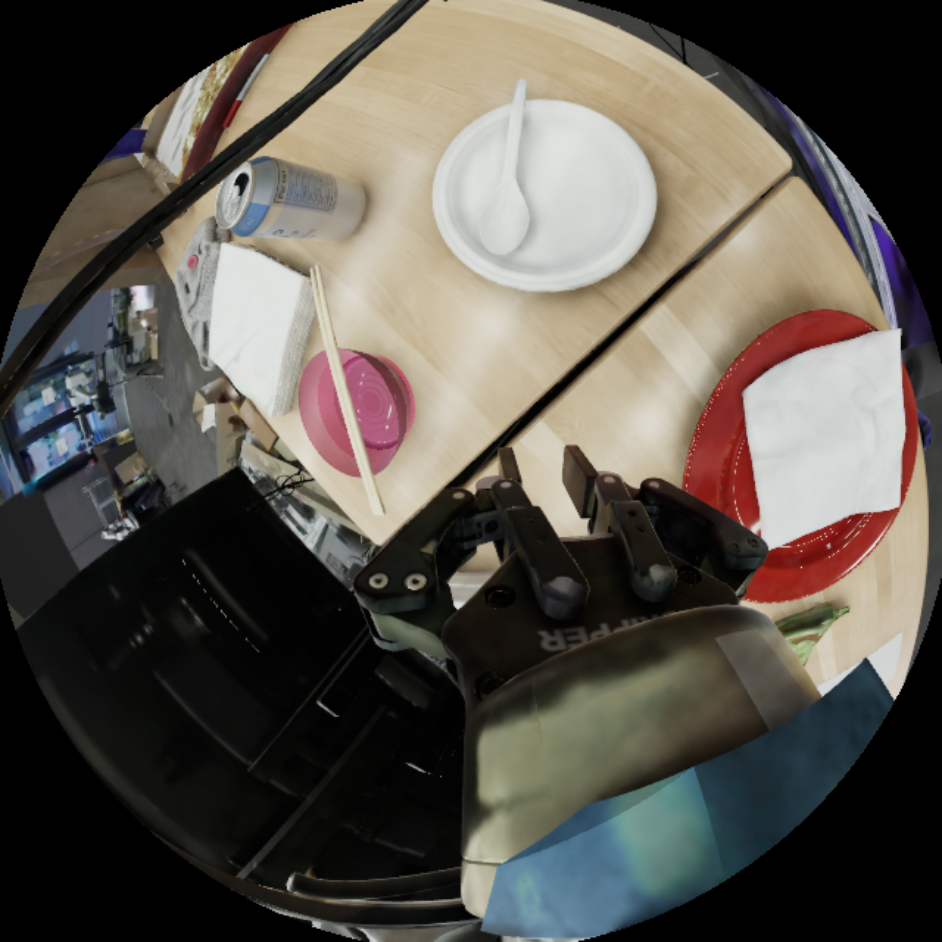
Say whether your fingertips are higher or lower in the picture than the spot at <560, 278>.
lower
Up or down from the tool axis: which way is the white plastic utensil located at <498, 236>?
up
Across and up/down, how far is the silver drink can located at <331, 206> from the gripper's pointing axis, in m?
left by 0.142, up by 0.173
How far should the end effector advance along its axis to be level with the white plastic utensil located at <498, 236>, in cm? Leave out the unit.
9.0
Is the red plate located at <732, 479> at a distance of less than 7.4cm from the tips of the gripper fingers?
no
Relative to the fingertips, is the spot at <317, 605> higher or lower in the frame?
lower
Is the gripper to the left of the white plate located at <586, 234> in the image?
yes
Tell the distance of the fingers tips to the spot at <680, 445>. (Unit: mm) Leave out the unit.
136
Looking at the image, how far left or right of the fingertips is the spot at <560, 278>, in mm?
right by 24
